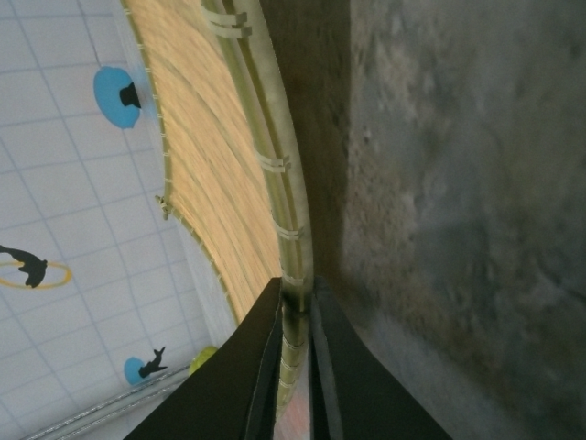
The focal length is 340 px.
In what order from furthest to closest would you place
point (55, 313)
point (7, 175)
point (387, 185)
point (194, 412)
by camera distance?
point (55, 313)
point (7, 175)
point (387, 185)
point (194, 412)

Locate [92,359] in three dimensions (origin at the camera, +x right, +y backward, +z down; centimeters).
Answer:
(-38.7, -64.9, 26.9)

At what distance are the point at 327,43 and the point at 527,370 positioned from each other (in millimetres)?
70

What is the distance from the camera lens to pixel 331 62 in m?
0.07

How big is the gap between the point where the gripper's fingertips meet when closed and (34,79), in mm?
553

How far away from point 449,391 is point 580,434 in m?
0.03

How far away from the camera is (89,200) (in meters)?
0.55

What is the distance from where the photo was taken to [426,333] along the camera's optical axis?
0.236 ft

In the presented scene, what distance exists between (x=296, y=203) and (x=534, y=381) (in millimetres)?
48

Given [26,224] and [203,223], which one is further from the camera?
[26,224]

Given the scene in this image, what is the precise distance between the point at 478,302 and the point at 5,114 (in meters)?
0.61

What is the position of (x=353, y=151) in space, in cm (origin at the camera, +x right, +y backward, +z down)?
(1.3, -7.5, -1.5)

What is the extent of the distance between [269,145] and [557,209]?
40 millimetres

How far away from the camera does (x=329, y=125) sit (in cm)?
8.0

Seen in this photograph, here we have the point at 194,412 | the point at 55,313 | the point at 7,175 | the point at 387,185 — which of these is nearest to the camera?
the point at 194,412

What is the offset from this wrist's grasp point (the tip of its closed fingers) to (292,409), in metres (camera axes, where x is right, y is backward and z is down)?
(-0.001, -0.115, 0.099)

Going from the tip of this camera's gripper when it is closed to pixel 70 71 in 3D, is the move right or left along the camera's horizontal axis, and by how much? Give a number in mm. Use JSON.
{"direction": "left", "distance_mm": 318}

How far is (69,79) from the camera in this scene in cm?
48.1

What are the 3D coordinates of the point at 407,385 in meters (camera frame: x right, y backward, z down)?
(0.029, -0.085, 0.041)

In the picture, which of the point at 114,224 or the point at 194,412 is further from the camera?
the point at 114,224

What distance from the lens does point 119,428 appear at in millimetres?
666

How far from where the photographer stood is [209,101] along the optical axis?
0.12 meters

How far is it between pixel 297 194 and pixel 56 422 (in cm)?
85.3

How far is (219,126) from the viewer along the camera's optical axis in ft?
0.40

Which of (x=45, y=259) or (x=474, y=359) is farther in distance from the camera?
(x=45, y=259)

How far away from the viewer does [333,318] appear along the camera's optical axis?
0.07 metres

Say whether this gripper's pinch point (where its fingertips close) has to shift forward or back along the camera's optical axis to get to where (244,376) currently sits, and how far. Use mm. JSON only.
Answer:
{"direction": "back", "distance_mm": 47}
